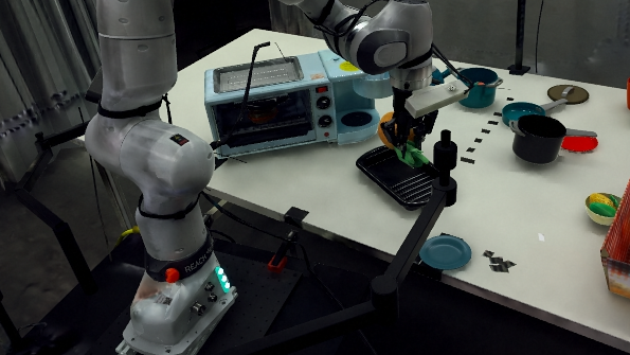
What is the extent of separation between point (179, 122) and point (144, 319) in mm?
830

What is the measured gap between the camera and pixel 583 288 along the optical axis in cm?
101.7

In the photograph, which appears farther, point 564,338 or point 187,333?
point 564,338

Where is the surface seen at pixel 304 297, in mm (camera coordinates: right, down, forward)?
(-21, 244, 1137)

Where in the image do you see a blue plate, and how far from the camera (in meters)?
(457, 254), 1.114 meters

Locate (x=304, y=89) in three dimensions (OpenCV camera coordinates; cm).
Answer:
(-2.6, -21.9, 137.3)

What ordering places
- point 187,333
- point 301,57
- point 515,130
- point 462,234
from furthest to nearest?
point 301,57, point 515,130, point 462,234, point 187,333

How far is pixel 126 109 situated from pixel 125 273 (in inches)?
20.26

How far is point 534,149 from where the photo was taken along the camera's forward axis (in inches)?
50.89

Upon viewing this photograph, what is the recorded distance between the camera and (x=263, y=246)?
7.678 ft

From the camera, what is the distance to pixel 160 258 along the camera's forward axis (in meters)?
0.984

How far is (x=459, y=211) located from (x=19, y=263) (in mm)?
2012

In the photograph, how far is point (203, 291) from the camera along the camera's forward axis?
3.363 ft

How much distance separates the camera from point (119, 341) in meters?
1.077

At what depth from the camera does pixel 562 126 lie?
4.324 ft

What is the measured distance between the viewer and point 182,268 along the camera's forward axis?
986 millimetres

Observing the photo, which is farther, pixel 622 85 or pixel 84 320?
pixel 622 85

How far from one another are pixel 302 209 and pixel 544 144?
0.584 m

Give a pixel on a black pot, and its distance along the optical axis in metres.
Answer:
(549, 136), 1.365 metres

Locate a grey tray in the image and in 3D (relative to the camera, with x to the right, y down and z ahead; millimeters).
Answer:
[291,69], at (-61, -286, 1459)
